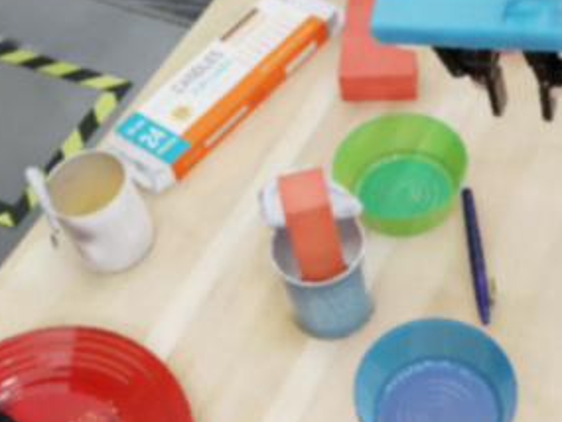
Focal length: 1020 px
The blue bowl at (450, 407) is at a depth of 78.4 centimetres.
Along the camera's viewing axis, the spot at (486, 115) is 96.8 centimetres out.
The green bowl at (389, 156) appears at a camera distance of 95.4 centimetres.
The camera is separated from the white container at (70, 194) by 93.5 centimetres.
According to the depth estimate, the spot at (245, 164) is 98.6 centimetres from the camera.
